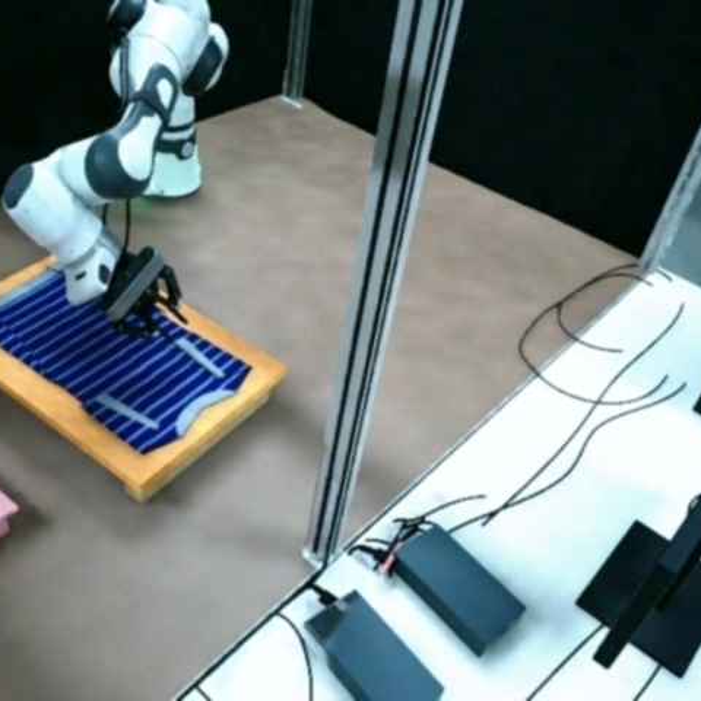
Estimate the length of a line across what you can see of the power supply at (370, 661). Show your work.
Physical span ≈ 10.0 cm
Opposite edges: (343, 686), (399, 636)
Apparent span = √((399 − 343)² + (686 − 636)²) = 75 px
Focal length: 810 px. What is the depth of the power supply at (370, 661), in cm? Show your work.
Distance from the camera = focal length × physical span / apparent span = 810 × 10.0 / 75 = 108.0 cm
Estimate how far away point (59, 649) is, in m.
1.106
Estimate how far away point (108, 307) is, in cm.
119.2
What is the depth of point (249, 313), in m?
1.680
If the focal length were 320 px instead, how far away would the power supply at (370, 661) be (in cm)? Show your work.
Distance from the camera = focal length × physical span / apparent span = 320 × 10.0 / 75 = 42.7 cm
